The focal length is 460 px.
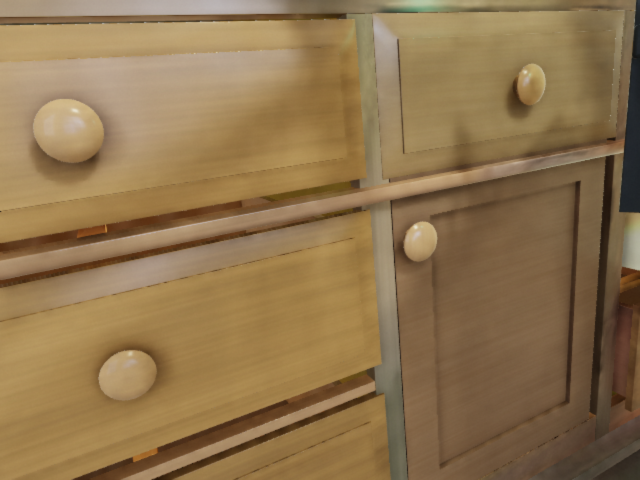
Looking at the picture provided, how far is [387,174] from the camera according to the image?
498 mm

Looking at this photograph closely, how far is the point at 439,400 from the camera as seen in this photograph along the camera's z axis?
0.615 meters

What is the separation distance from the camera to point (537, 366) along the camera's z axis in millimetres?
693

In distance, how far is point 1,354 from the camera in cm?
36.4

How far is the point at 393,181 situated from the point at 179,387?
11.91 inches

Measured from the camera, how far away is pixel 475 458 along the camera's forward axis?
662 mm

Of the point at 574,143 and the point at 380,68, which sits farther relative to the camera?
the point at 574,143

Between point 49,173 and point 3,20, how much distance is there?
4.48 inches

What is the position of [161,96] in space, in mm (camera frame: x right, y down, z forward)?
(-130, -117, 377)

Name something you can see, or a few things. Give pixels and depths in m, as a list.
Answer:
- drawer (529,81): 0.524 m

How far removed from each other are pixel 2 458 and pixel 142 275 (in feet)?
0.604

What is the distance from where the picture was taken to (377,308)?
0.530 meters

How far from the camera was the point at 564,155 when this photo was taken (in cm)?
59.1

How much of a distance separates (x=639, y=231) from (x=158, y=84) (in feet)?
2.331

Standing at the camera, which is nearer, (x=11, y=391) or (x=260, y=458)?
(x=11, y=391)

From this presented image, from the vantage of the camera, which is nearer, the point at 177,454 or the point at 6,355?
the point at 6,355

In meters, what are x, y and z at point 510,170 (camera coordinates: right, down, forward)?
(0.230, -0.084, 0.557)

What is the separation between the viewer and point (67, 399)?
1.287ft
